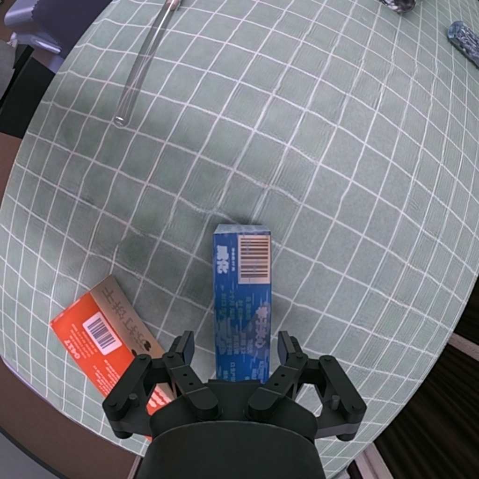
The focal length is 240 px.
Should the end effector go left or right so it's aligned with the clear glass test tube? left
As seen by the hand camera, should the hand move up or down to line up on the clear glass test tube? up
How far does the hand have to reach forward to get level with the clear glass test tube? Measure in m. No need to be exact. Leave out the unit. 0.04
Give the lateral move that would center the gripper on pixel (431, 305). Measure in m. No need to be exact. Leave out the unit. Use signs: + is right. 0.26
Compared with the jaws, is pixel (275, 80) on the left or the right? right
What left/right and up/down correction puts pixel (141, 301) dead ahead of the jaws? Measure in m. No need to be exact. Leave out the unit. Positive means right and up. -0.10, 0.01
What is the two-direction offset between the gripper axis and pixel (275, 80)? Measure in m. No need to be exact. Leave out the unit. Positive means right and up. 0.04, 0.25
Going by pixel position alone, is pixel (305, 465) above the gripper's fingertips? no
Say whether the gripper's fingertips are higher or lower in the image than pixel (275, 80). lower
